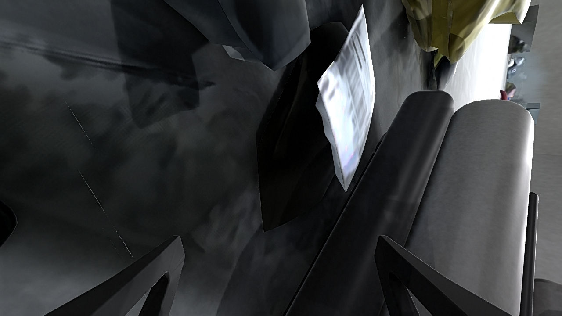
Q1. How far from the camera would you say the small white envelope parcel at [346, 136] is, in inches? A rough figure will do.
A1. 9 in

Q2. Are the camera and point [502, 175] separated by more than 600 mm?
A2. No

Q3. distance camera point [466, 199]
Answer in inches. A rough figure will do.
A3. 9 in

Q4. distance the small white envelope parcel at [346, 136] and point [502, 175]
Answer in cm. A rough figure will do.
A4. 16 cm

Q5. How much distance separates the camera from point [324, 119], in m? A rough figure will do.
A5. 0.21 m

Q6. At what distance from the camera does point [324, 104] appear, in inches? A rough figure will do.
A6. 7 in

